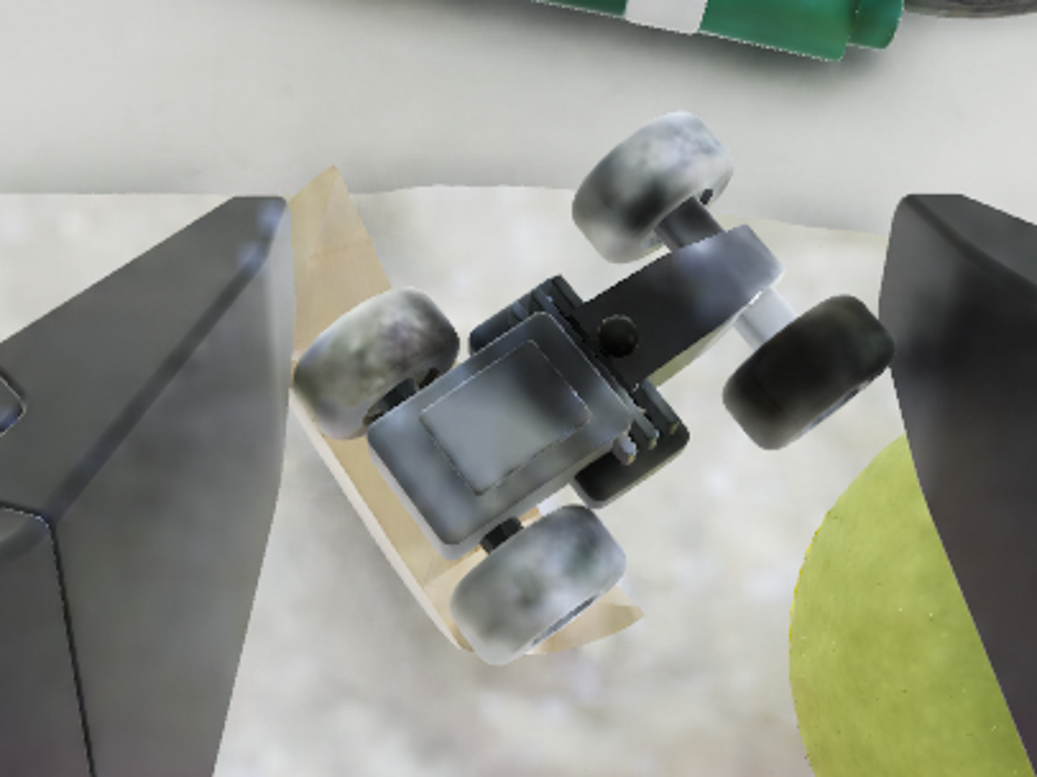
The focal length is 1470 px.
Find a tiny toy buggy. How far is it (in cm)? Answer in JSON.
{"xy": [560, 425], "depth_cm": 9.8}
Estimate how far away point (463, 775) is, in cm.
21.1
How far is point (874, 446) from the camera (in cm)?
21.8
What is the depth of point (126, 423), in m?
0.07
